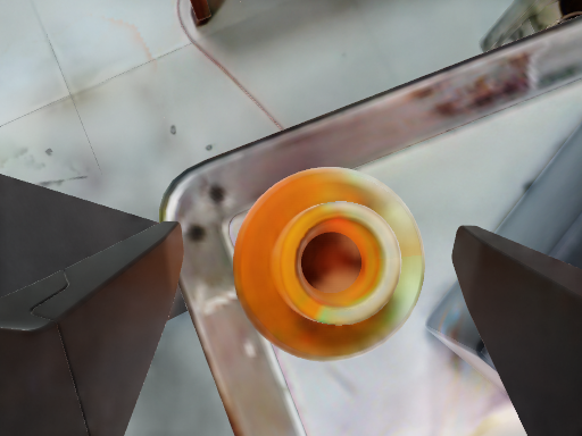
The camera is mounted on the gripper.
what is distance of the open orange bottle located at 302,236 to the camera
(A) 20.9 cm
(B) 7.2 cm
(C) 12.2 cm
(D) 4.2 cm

B

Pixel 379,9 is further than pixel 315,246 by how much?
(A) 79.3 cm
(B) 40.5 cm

A

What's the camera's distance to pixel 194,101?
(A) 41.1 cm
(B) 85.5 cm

B

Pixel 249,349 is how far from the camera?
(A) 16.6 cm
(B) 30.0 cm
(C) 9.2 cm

A

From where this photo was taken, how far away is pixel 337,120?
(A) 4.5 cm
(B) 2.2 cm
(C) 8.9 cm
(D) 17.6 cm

D

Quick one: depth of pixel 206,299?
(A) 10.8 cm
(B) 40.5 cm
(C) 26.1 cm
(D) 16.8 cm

D

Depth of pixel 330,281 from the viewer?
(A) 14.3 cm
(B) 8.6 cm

B

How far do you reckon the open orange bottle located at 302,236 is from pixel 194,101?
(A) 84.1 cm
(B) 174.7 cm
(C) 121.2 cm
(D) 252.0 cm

A

